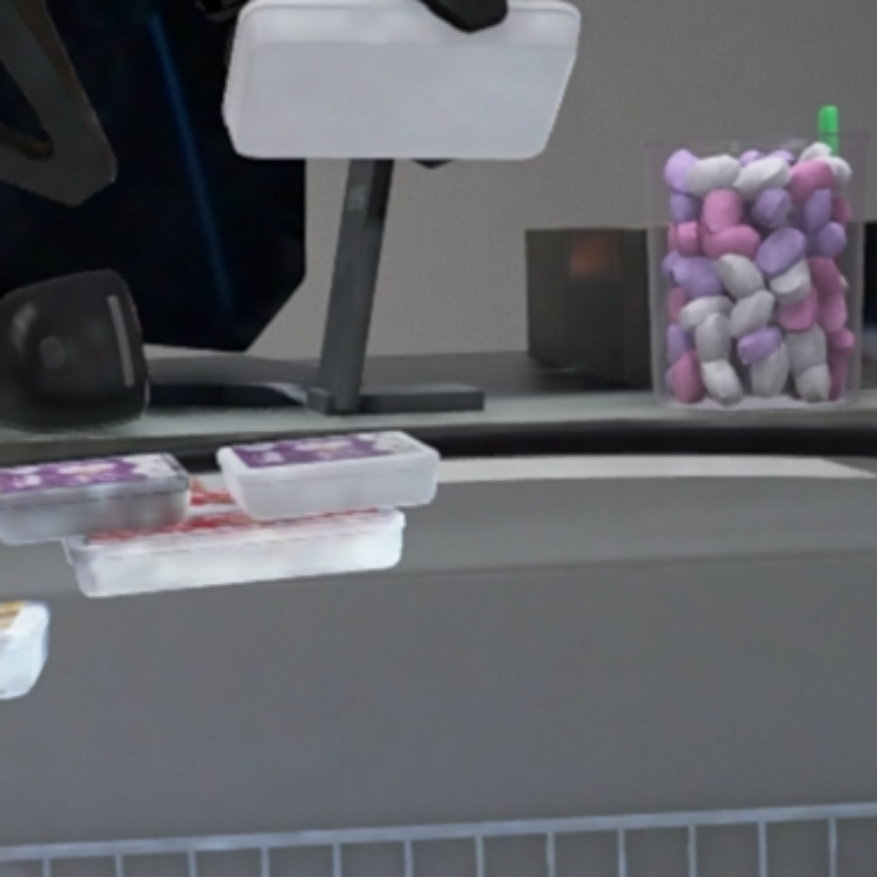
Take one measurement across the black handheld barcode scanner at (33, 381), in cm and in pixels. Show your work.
True span ≈ 6.4 cm
Endpoints: (15, 290), (44, 433)
Apparent span = √((44 − 15)² + (433 − 290)²) = 146 px
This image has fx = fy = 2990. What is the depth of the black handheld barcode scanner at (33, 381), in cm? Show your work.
Depth = focal length × true span / apparent span = 2990 × 6.4 / 146 = 131.1 cm
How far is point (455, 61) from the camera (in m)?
0.846
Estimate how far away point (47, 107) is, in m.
0.682
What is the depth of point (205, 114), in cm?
150.1
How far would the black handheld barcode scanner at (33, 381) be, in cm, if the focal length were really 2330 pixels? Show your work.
Depth = focal length × true span / apparent span = 2330 × 6.4 / 146 = 102.1 cm
